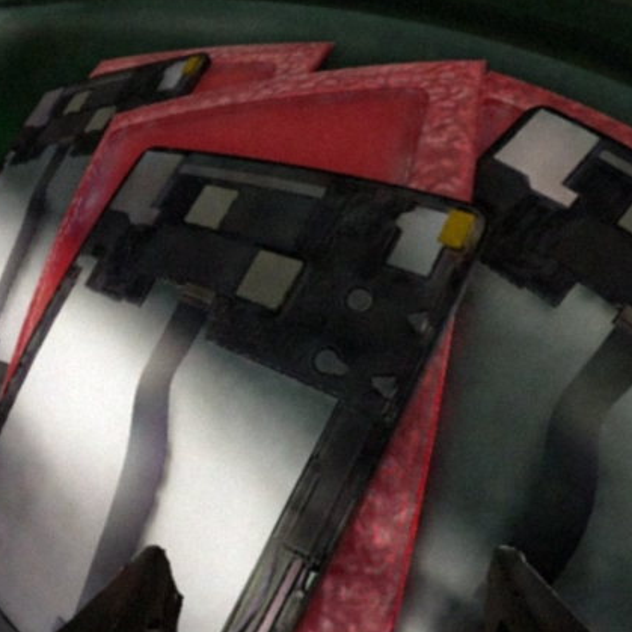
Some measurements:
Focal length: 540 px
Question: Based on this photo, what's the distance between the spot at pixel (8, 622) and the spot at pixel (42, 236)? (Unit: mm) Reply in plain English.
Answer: roughly 191 mm

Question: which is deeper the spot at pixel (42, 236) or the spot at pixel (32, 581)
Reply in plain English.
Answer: I'd go with the spot at pixel (42, 236).

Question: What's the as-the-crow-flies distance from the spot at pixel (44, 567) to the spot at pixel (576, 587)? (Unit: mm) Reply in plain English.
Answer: Just about 178 mm.

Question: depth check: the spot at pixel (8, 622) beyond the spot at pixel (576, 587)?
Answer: Yes.

